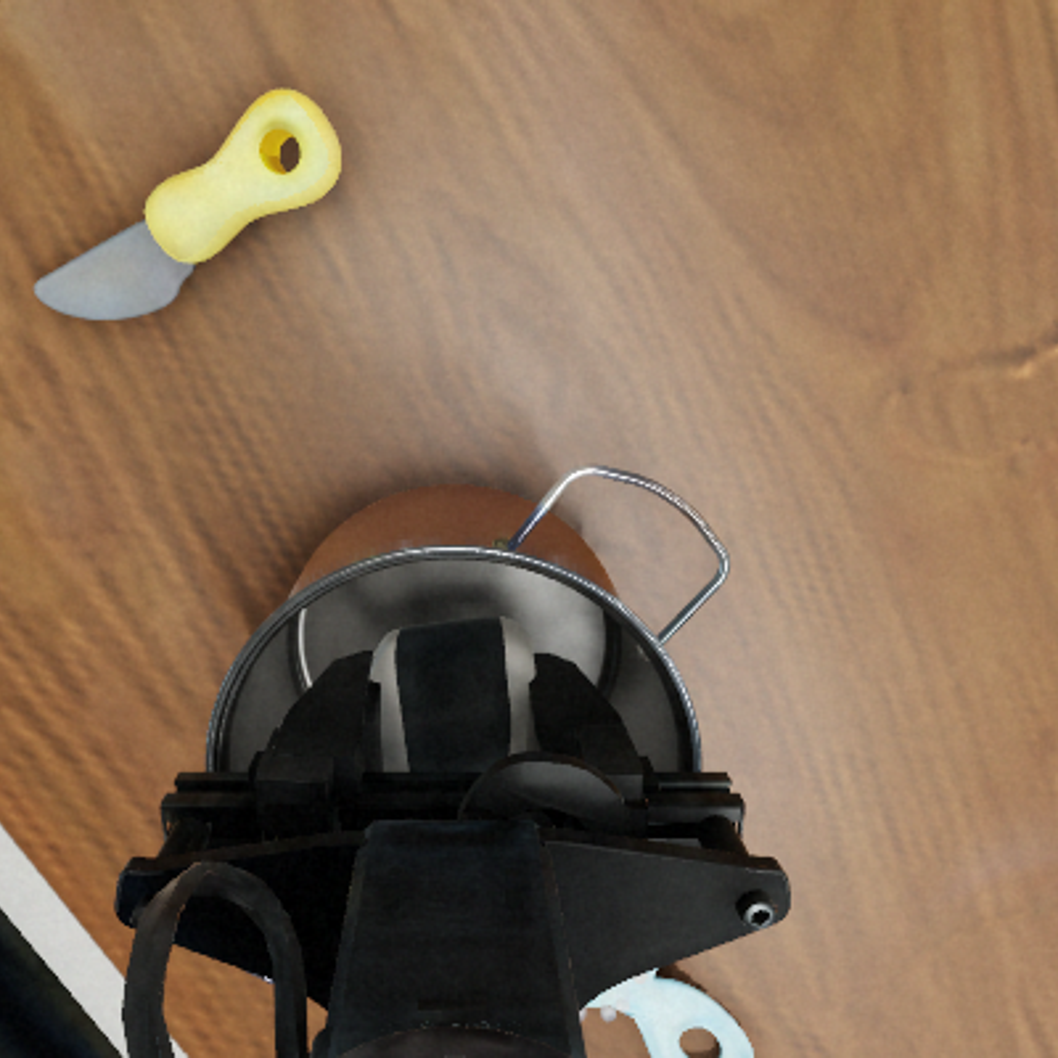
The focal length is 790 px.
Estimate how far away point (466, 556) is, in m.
0.14
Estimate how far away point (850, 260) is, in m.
0.19
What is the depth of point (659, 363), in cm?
19.8
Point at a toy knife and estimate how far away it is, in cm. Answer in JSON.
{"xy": [136, 252], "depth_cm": 18.3}
